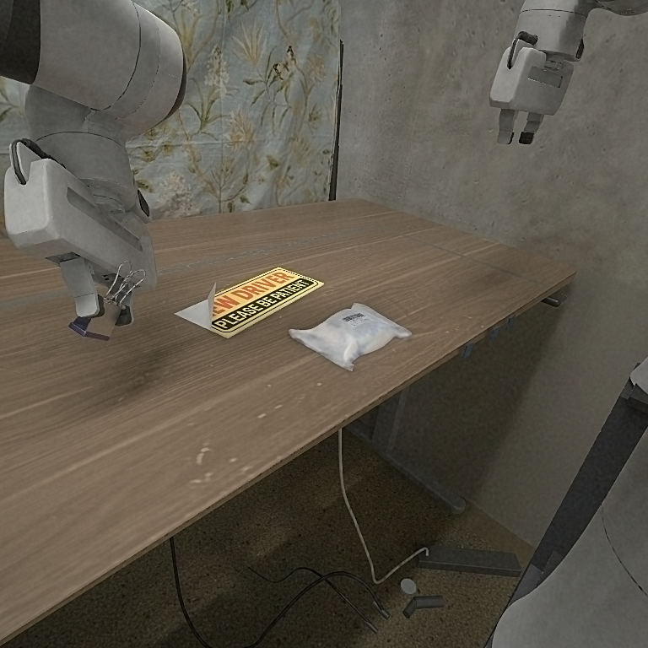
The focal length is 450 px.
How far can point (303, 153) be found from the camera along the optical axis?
1.329 m

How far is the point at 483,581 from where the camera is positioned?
4.402 ft

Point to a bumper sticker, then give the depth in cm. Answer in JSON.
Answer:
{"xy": [230, 314], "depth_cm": 68.0}

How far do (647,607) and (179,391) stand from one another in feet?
1.453

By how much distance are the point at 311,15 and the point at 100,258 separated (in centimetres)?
110.3

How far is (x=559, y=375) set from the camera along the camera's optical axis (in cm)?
125.9

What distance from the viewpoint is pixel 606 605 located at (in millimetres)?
220

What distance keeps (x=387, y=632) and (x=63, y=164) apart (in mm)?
1302

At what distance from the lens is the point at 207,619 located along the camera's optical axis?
1.155 metres

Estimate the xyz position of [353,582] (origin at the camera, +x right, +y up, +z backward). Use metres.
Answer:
(0.084, -0.747, -1.290)

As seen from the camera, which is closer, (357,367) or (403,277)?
(357,367)

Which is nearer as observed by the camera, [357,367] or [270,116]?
[357,367]

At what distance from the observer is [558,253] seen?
3.859 feet

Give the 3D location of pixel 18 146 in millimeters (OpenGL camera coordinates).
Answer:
(-230, 134, -336)

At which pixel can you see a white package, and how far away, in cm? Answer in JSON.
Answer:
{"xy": [349, 326], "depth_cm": 63.4}

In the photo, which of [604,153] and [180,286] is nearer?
[180,286]

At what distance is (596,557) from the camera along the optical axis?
0.232m

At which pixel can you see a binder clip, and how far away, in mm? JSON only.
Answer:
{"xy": [93, 329], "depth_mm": 408}

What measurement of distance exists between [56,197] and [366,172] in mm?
1302

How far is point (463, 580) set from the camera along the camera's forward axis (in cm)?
133.8

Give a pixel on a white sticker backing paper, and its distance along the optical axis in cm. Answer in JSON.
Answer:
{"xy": [198, 310], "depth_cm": 68.4}
